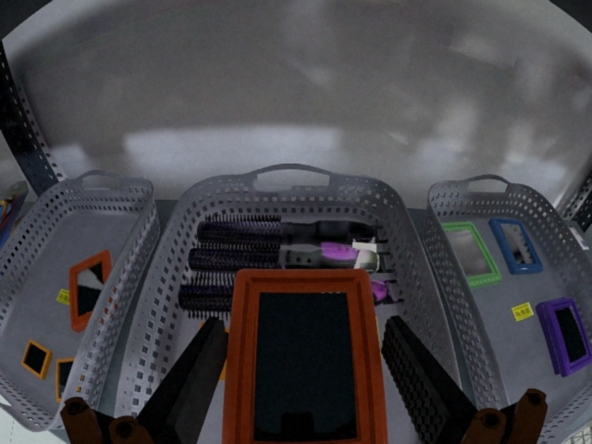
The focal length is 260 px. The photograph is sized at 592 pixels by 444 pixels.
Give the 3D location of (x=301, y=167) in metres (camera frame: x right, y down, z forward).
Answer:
(0.006, -0.064, 0.308)

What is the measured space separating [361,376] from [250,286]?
0.073 m

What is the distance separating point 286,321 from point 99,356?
0.710 feet

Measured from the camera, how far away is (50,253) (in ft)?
1.000

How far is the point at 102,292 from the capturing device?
0.195 metres

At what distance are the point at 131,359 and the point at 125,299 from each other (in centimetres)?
10.2

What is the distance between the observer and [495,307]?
25.3cm

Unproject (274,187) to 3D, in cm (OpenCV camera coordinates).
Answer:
(-2.7, -4.3, 32.5)

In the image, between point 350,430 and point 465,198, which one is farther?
point 465,198

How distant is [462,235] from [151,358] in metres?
0.400

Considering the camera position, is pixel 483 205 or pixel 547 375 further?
pixel 483 205

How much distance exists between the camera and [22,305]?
234 millimetres

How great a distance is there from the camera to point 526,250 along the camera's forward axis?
0.300 meters

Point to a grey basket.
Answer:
(49, 275)

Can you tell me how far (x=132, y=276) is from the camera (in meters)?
0.261

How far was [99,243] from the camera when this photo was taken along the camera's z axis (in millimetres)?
324

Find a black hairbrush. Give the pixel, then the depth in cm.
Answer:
[194,293], 24.2 cm

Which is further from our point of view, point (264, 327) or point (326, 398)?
point (264, 327)

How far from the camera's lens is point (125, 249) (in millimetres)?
235
